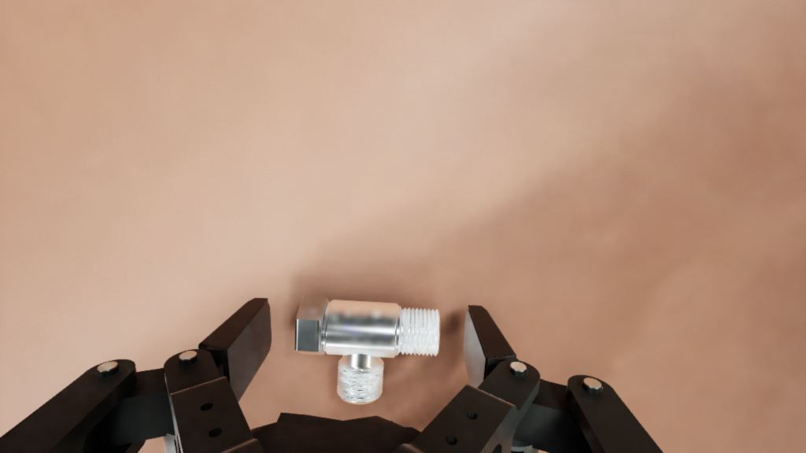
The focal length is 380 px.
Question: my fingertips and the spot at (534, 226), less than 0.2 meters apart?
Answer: yes

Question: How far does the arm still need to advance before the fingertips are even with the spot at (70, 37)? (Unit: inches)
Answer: 0.8 inches

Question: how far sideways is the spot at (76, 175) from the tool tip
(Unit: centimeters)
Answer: left: 12.6 centimeters

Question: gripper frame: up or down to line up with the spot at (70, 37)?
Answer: up

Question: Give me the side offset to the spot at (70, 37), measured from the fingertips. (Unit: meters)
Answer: left: 0.124 meters

